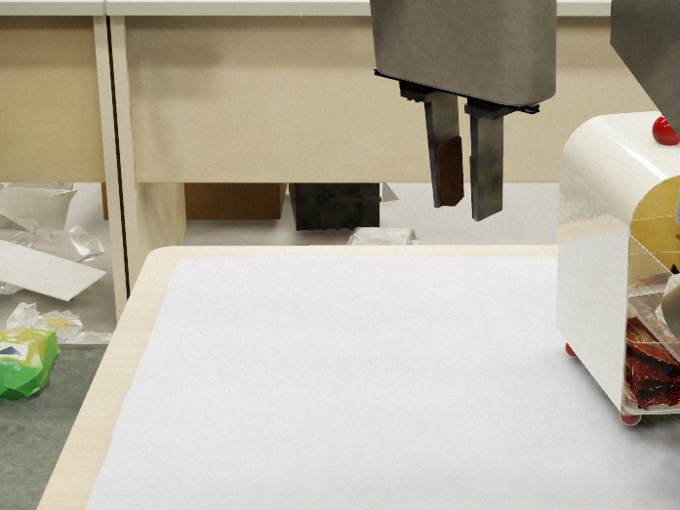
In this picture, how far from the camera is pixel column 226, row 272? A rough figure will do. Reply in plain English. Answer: Somewhere near 133 centimetres.
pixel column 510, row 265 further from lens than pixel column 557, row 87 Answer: Nope.
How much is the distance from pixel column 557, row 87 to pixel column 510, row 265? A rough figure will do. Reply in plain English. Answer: About 125 centimetres, straight-line.
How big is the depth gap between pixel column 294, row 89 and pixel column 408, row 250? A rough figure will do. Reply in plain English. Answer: That's about 110 centimetres.
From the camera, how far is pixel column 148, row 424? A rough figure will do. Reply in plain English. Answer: Maybe 104 centimetres.
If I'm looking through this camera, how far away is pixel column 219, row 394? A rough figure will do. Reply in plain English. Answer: Around 109 centimetres.
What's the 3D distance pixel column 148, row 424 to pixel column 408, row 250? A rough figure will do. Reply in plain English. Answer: Around 47 centimetres, point to point.
